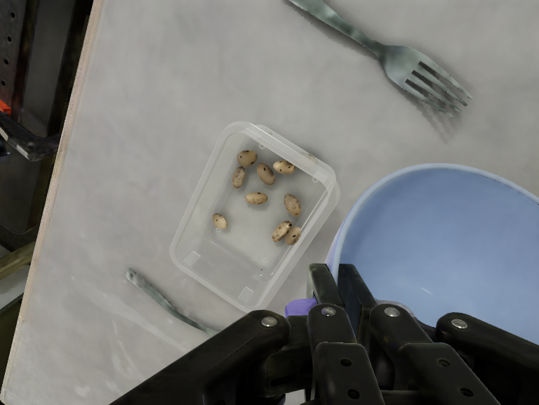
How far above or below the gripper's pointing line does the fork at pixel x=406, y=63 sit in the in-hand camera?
up 9.7 centimetres
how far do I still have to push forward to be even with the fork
15.2 centimetres
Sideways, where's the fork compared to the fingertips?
right 8.1 centimetres
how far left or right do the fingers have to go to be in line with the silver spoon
left 16.8 centimetres
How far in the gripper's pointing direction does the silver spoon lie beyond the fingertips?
27.9 centimetres
